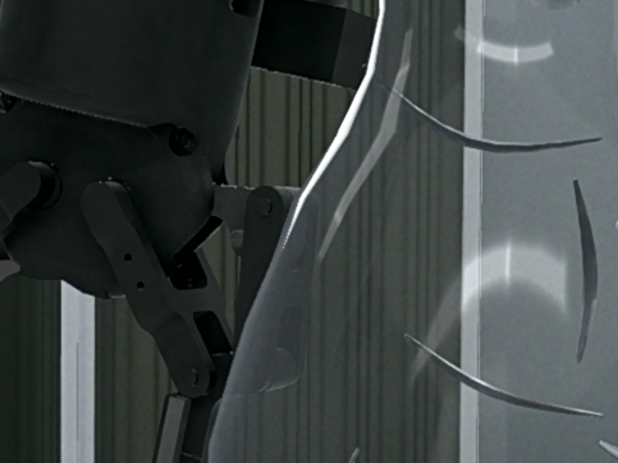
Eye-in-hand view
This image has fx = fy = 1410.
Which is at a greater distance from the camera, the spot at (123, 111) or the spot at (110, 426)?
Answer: spot at (110, 426)
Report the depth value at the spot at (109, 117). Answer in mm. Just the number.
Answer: 405
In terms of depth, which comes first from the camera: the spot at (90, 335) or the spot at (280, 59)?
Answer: spot at (280, 59)
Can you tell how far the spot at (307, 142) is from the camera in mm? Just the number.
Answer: 1725
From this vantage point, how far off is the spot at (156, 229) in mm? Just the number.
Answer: 420
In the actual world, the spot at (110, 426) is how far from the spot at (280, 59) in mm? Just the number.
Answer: 1216
